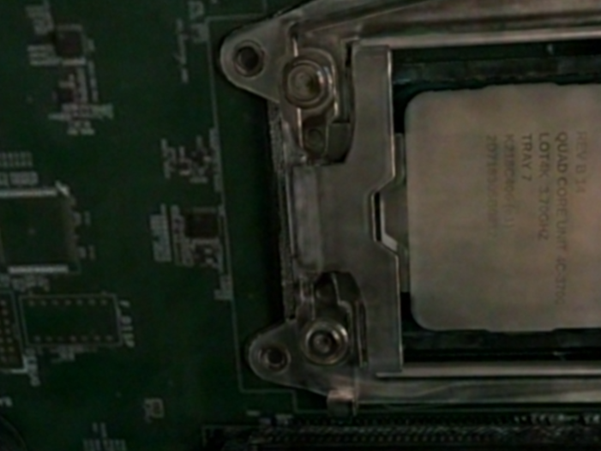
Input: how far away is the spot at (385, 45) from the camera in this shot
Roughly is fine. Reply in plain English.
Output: 12 cm, roughly.
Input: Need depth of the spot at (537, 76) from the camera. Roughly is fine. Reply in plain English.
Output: 12 cm or so.
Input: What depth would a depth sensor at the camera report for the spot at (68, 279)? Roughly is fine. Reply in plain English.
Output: 15 cm from the camera.
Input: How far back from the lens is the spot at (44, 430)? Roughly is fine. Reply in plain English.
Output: The camera is 16 cm from the spot at (44, 430).
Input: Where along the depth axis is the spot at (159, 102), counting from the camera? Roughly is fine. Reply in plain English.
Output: Approximately 14 cm.
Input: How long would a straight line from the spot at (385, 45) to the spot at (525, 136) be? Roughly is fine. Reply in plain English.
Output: Straight line: 3 cm.
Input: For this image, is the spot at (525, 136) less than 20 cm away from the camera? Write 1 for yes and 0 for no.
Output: 1
